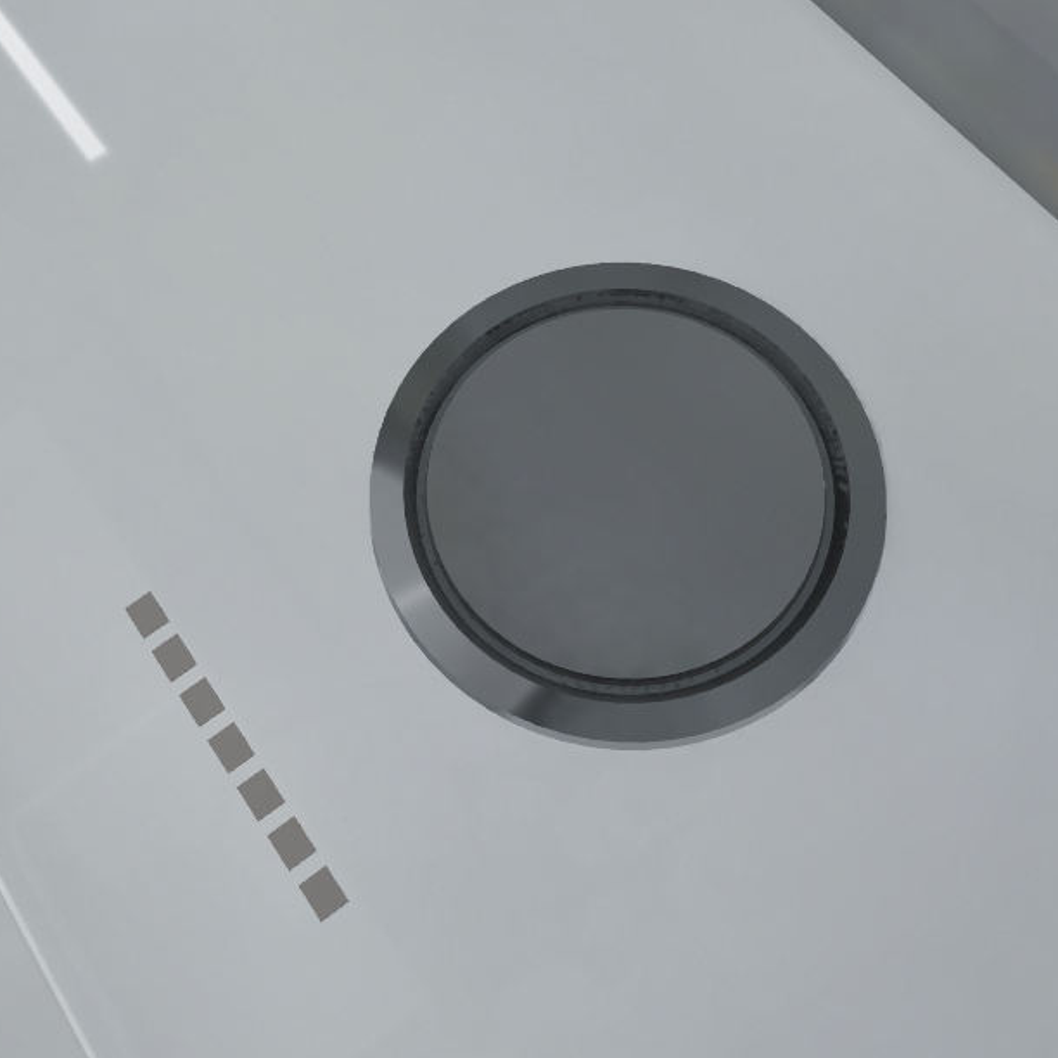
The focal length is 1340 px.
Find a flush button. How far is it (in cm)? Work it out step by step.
Location: (630, 467)
Edge pixels: (423, 497), (826, 497)
Apparent span = 826 - 423 = 403 px
True span ≈ 5.0 cm
Depth = focal length * true span / apparent span = 1340 * 5.0 / 403 = 16.6 cm
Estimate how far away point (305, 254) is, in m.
0.19
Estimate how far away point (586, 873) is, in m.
0.16
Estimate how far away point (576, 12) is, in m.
0.20
